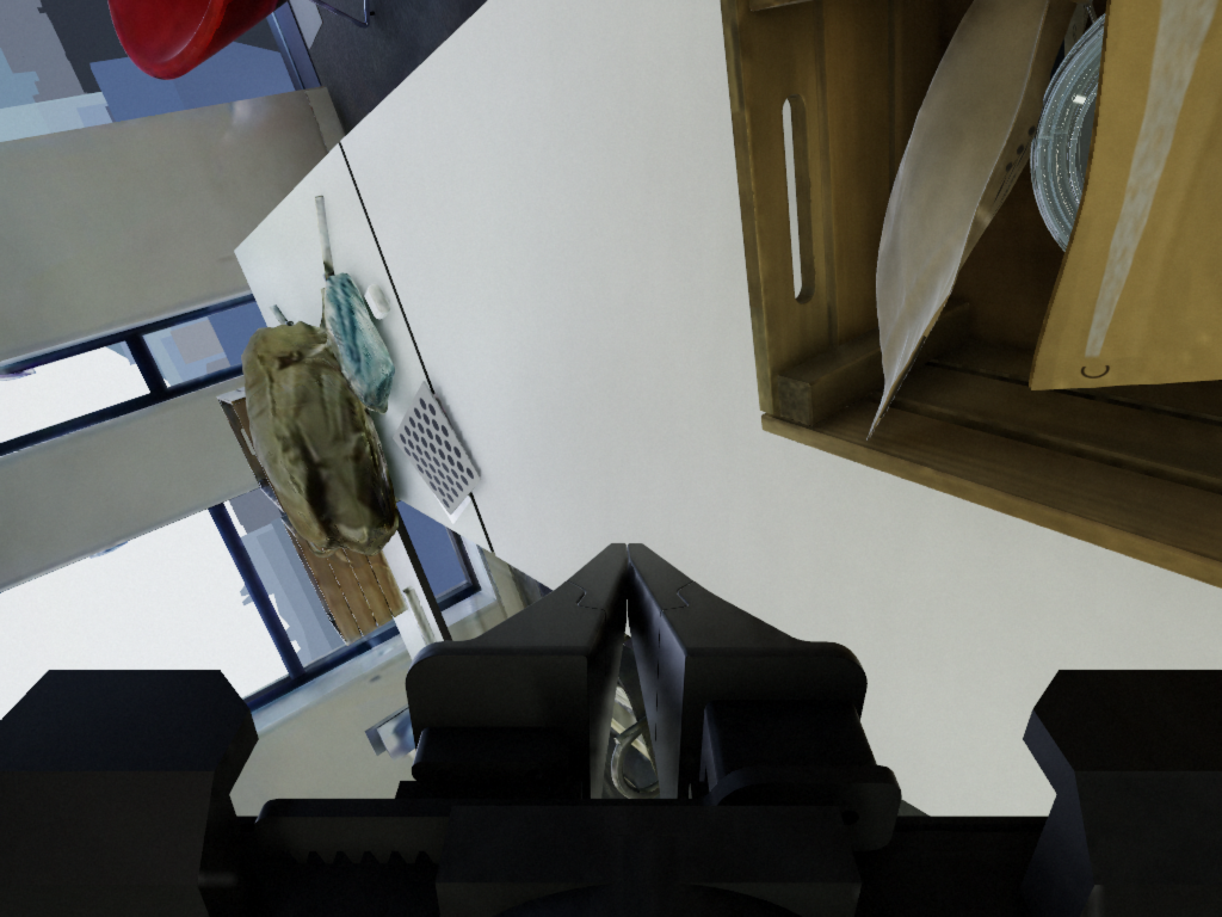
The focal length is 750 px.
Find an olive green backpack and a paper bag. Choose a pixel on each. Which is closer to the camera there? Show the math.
Olive green backpack: at (344, 479), depth ≈ 158.0 cm
Paper bag: at (973, 155), depth ≈ 25.3 cm
Depths: 25.3 < 158.0
Closer: paper bag
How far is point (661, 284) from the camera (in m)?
0.64
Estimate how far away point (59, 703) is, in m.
0.10
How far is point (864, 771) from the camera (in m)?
0.10
